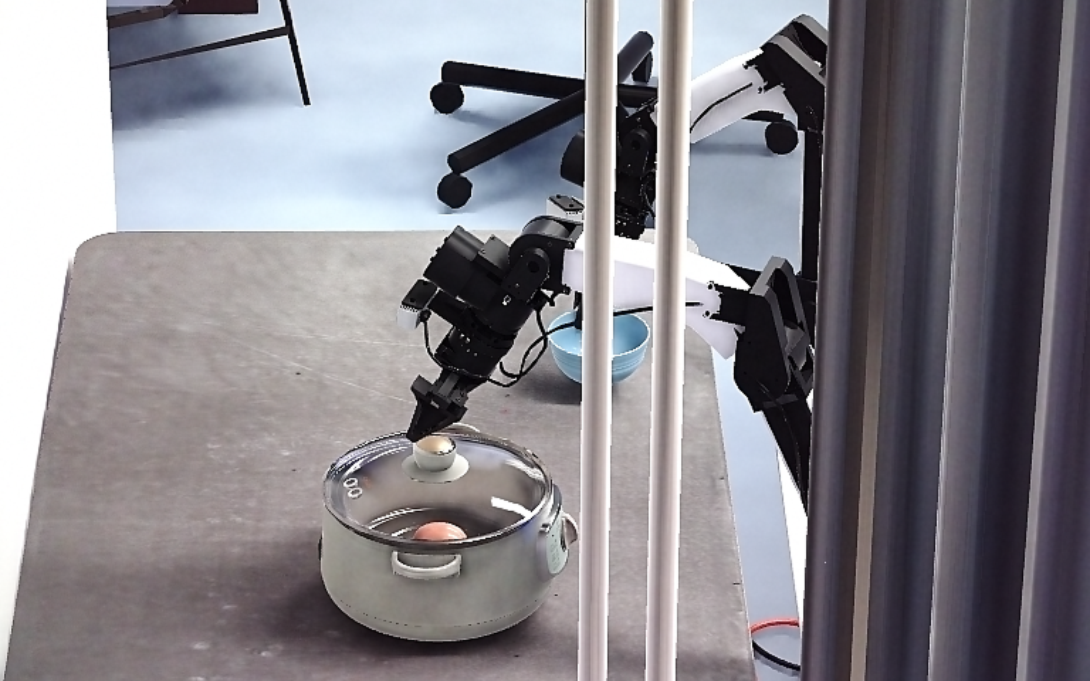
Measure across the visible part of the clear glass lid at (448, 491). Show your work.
Actual size ≈ 23.7 cm
Edges: (320, 491), (549, 491)
Size in the image = 549 - 320 = 229 px
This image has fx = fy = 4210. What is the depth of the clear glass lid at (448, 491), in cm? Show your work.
Distance = focal length * actual size / size in the image = 4210 * 23.7 / 229 = 435.7 cm
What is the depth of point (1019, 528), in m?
2.981
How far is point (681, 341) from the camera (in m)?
2.967
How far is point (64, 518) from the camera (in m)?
4.592
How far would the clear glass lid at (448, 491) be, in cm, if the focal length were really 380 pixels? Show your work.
Distance = focal length * actual size / size in the image = 380 * 23.7 / 229 = 39.3 cm
